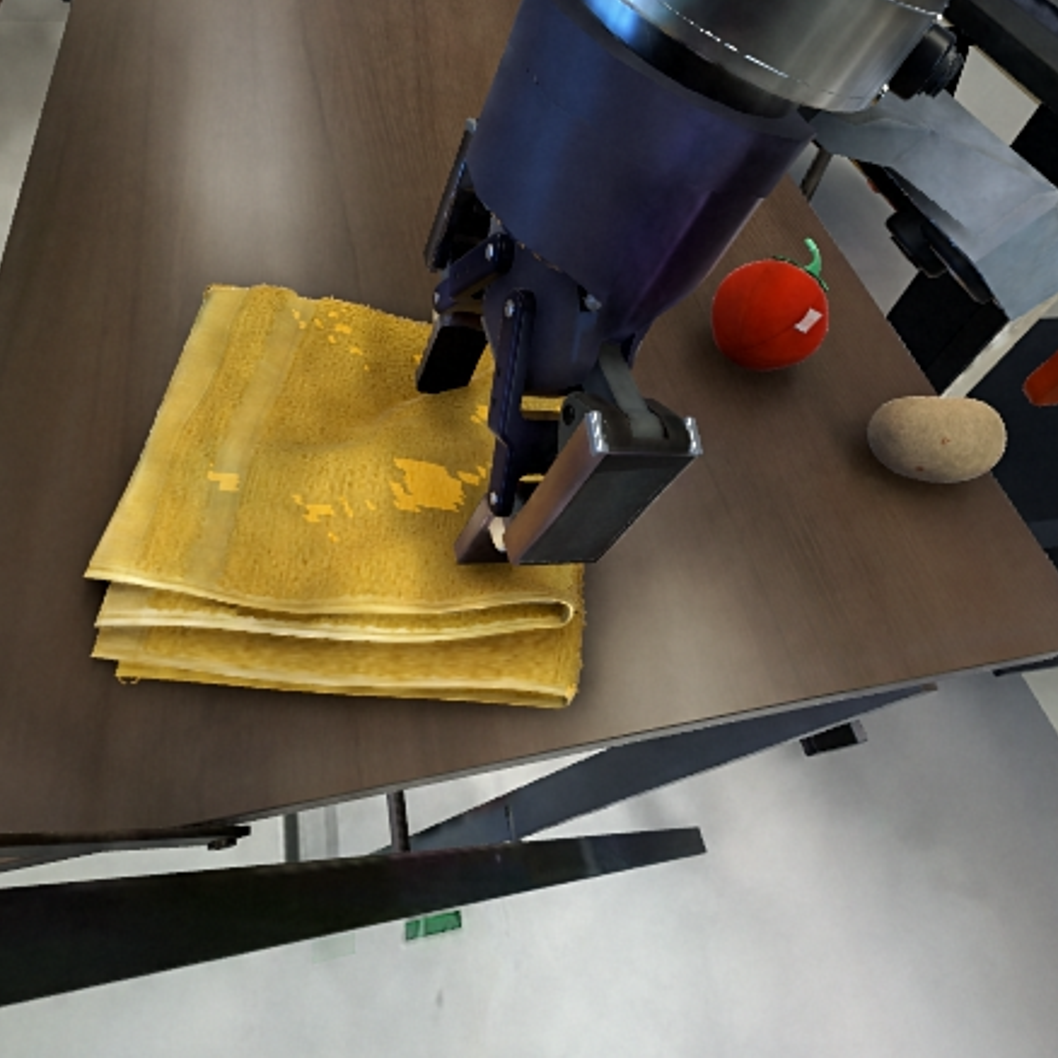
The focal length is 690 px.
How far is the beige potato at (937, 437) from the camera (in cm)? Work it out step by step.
Actual size ≈ 3.8 cm
Edge pixels: (937, 396), (937, 482)
Apparent size = 482 - 396 = 86 px
Distance = focal length * actual size / apparent size = 690 * 3.8 / 86 = 30.5 cm
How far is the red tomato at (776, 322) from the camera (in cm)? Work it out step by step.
Actual size ≈ 5.1 cm
Edge pixels: (752, 263), (794, 364)
Apparent size = sqrt((794 - 752)^2 + (364 - 263)^2) = 109 px
Distance = focal length * actual size / apparent size = 690 * 5.1 / 109 = 32.3 cm
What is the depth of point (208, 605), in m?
0.236
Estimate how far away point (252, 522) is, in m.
0.252
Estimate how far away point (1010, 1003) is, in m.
0.820
